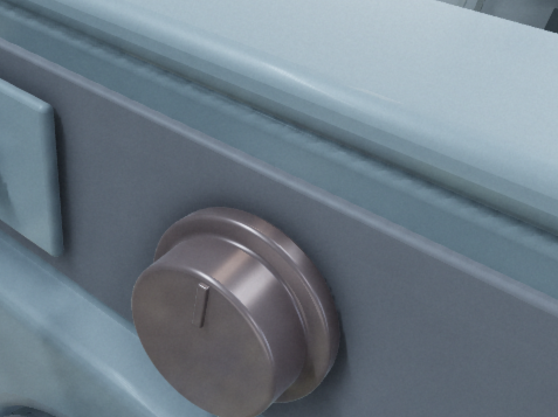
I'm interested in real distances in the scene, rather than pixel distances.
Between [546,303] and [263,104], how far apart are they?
0.190 feet

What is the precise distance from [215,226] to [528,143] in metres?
0.057

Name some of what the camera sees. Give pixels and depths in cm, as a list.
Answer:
- washing machine dial [277, 322]: 9.0 cm

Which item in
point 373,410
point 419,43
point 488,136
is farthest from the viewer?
point 419,43

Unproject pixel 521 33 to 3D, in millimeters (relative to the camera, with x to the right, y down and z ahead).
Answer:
(78, -56, 170)

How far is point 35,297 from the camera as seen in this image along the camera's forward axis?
0.509 ft

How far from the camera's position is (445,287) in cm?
8.5

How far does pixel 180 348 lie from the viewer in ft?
0.332

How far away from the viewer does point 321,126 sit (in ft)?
0.287

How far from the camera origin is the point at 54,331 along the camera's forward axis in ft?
0.482

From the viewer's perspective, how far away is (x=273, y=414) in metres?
0.123

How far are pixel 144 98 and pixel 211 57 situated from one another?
24mm

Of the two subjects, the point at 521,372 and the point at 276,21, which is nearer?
the point at 521,372

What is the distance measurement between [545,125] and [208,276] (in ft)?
0.209

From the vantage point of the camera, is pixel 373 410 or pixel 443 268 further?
pixel 373 410

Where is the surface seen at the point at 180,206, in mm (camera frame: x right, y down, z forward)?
(-23, 0, 112)

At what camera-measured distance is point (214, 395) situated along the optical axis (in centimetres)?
10.1

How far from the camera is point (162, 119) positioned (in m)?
0.106
